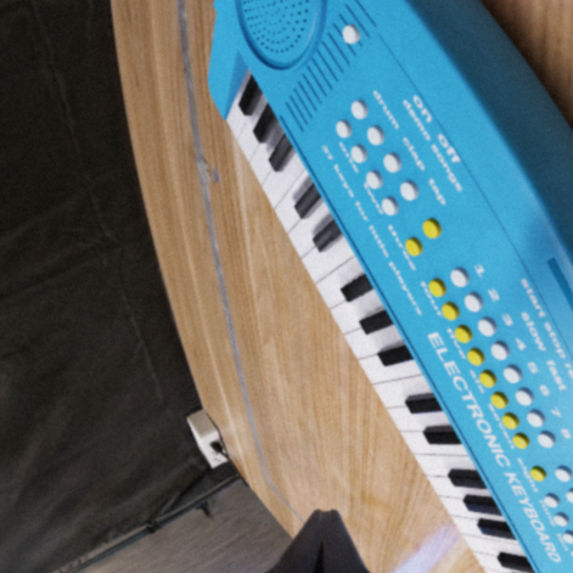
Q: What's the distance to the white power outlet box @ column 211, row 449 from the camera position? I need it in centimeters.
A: The white power outlet box @ column 211, row 449 appears at a camera distance of 101 cm.
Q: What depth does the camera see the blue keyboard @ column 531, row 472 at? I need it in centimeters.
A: The depth of the blue keyboard @ column 531, row 472 is 16 cm.
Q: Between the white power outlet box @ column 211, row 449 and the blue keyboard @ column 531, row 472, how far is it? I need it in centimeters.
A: From the blue keyboard @ column 531, row 472 to the white power outlet box @ column 211, row 449 it is 94 cm.
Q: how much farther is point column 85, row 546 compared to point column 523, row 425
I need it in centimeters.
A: Relative to the camera, point column 85, row 546 is deeper than point column 523, row 425 by 88 cm.
